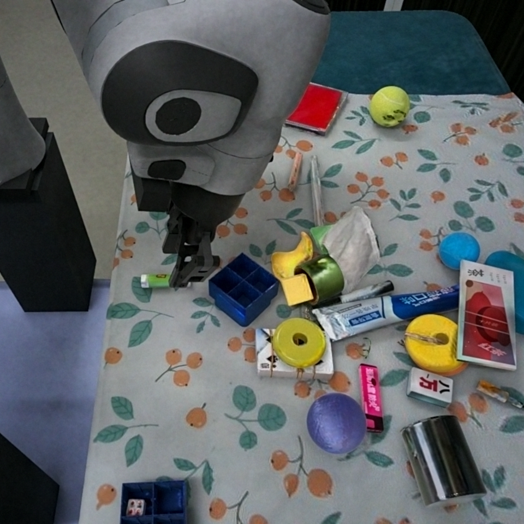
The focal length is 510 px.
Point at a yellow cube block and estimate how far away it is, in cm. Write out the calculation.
Location: (295, 287)
Edge pixels: (292, 275), (301, 302)
Apparent size = √((301 - 292)² + (302 - 275)²) = 28 px
Actual size ≈ 3.9 cm
Depth = focal length · actual size / apparent size = 510 · 3.9 / 28 = 71.0 cm
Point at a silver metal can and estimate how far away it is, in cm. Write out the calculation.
Location: (448, 478)
Edge pixels: (413, 471), (471, 451)
Apparent size = √((471 - 413)² + (471 - 451)²) = 61 px
Actual size ≈ 6.2 cm
Depth = focal length · actual size / apparent size = 510 · 6.2 / 61 = 51.8 cm
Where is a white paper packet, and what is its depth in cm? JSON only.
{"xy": [355, 239], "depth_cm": 73.3}
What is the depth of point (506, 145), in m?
0.885
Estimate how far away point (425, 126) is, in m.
0.911
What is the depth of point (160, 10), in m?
0.330
